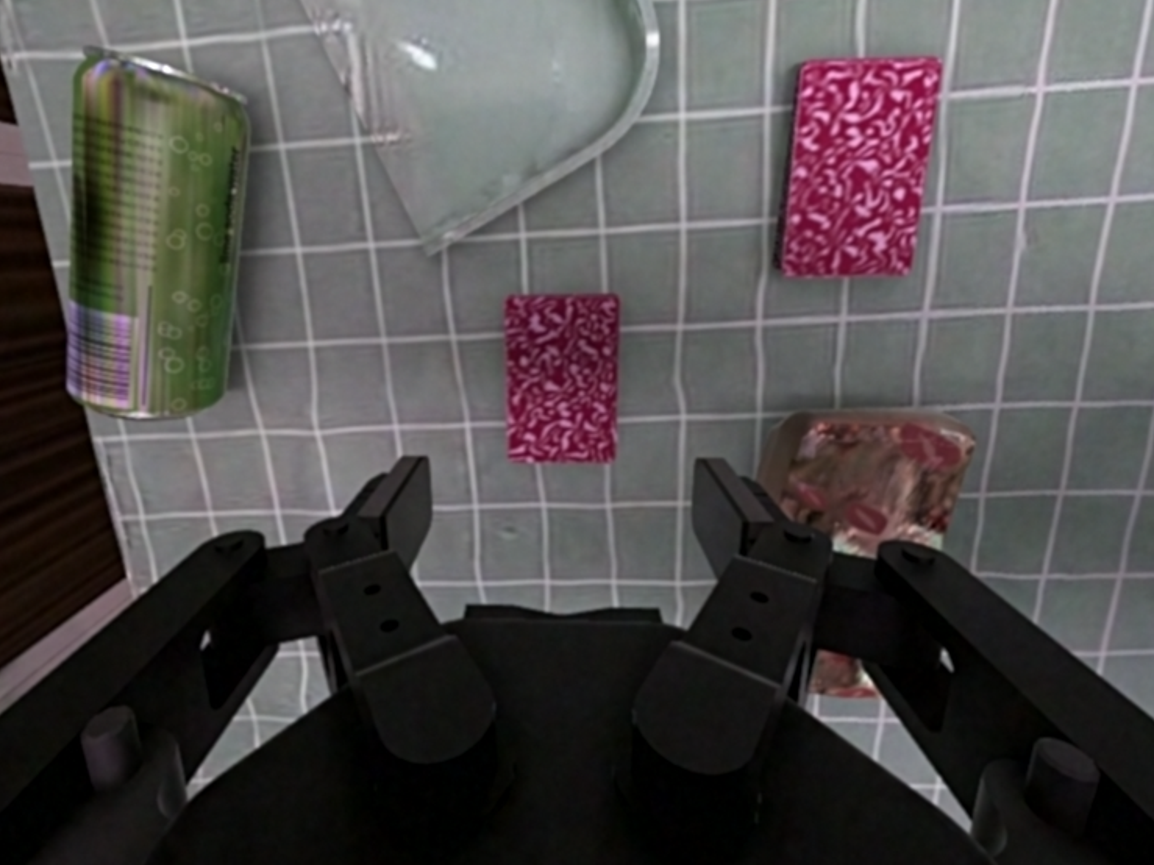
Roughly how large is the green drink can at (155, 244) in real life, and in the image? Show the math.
Actual size ~ 14.2 cm
Edge pixels: (148, 419), (163, 64)
Size in pixels = sqrt((163 - 148)**2 + (419 - 64)**2) = 355 px
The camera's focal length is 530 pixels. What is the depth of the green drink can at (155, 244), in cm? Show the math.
Distance = focal length * actual size / size in pixels = 530 * 14.2 / 355 = 21.2 cm
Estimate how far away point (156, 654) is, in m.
0.074
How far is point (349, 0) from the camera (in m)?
0.233
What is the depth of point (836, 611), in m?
0.095
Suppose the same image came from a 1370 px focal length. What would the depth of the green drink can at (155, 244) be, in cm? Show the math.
Distance = focal length * actual size / size in pixels = 1370 * 14.2 / 355 = 54.8 cm
